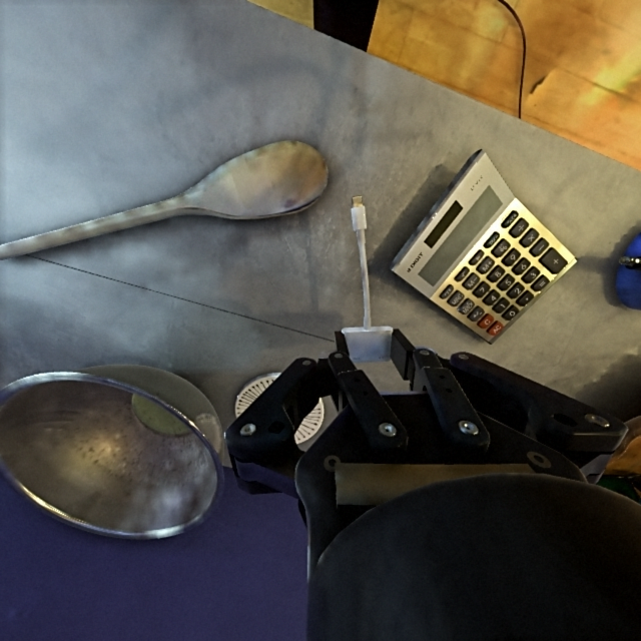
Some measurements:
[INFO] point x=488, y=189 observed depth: 16 cm
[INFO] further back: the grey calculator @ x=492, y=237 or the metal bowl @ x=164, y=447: the metal bowl
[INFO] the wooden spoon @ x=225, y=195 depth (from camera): 18 cm
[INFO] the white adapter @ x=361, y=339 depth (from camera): 16 cm
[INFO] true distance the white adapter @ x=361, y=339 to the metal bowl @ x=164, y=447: 29 cm
